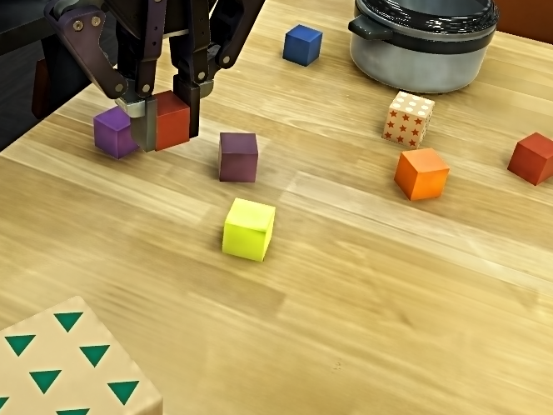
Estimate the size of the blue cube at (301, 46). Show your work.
Real size ≈ 3.5 cm
Edge pixels: (296, 63), (308, 27)
Apparent size = √((308 - 296)² + (63 - 27)²) = 38 px
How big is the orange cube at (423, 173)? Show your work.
Real size ≈ 4.0 cm
Edge pixels: (394, 177), (448, 170)
Apparent size = √((448 - 394)² + (177 - 170)²) = 54 px
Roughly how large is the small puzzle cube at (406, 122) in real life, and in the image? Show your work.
Real size ≈ 4.0 cm
Edge pixels: (400, 144), (414, 95)
Apparent size = √((414 - 400)² + (144 - 95)²) = 51 px
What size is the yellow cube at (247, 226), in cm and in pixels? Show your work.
Real size ≈ 3.5 cm
Edge pixels: (241, 256), (254, 202)
Apparent size = √((254 - 241)² + (256 - 202)²) = 56 px
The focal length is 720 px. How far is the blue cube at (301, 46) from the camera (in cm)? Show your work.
Depth = focal length × real size / apparent size = 720 × 3.5 / 38 = 66.3 cm
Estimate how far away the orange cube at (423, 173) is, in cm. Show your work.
Depth = focal length × real size / apparent size = 720 × 4.0 / 54 = 53.3 cm
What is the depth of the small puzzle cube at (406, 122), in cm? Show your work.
Depth = focal length × real size / apparent size = 720 × 4.0 / 51 = 56.5 cm
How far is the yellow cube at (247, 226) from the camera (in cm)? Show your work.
Depth = focal length × real size / apparent size = 720 × 3.5 / 56 = 45.0 cm
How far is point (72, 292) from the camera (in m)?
0.420
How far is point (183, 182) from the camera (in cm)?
50.8
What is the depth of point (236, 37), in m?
0.440
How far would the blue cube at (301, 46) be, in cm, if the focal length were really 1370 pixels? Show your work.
Depth = focal length × real size / apparent size = 1370 × 3.5 / 38 = 126.2 cm
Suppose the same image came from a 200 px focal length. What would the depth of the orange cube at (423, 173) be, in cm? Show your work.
Depth = focal length × real size / apparent size = 200 × 4.0 / 54 = 14.8 cm
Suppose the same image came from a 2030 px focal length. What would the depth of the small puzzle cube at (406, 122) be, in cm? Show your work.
Depth = focal length × real size / apparent size = 2030 × 4.0 / 51 = 159.2 cm
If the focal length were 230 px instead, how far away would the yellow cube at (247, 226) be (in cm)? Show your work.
Depth = focal length × real size / apparent size = 230 × 3.5 / 56 = 14.4 cm
